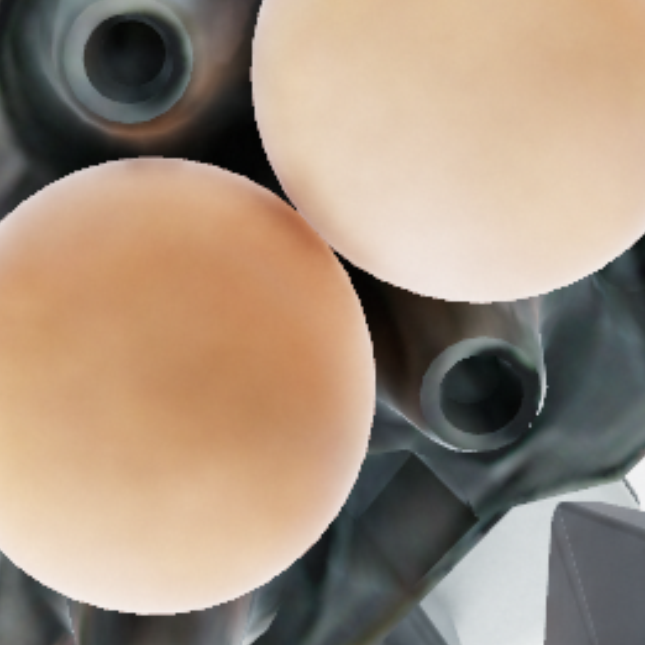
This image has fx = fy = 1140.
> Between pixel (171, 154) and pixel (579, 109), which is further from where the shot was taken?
pixel (171, 154)
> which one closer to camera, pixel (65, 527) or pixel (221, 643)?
pixel (65, 527)
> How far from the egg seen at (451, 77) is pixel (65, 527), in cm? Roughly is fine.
4
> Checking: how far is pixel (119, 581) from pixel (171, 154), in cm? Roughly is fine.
5
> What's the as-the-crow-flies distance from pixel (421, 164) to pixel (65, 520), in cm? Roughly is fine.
4
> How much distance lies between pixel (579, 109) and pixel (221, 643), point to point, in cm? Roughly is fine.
7
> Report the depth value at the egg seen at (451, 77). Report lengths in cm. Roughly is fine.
8
